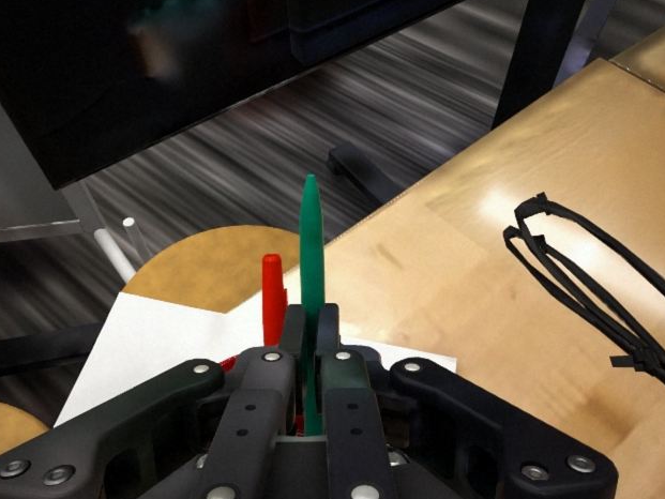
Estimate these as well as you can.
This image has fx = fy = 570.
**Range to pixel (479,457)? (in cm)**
about 13.6 centimetres

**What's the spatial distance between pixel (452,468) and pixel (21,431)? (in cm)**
about 63.3 centimetres

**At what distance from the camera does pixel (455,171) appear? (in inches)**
about 16.6 inches

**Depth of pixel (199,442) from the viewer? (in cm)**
about 14.9 centimetres

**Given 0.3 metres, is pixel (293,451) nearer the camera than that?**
yes

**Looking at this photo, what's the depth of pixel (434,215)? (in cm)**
about 39.7 centimetres

